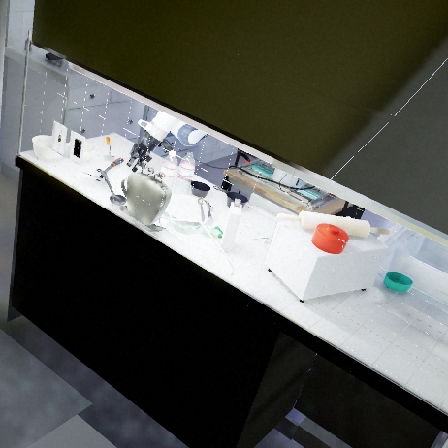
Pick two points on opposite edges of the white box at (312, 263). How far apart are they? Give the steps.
True size ≈ 41.0 cm
Edge pixels: (266, 256), (377, 274)
Apparent size = √((377 - 266)² + (274 - 256)²) = 112 px
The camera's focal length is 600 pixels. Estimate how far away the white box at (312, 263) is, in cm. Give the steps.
Depth = focal length × true size / apparent size = 600 × 41.0 / 112 = 219.6 cm
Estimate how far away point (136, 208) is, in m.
2.273
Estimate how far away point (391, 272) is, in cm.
234.6
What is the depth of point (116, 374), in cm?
268.0
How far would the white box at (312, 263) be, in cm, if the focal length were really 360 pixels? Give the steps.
Depth = focal length × true size / apparent size = 360 × 41.0 / 112 = 131.8 cm
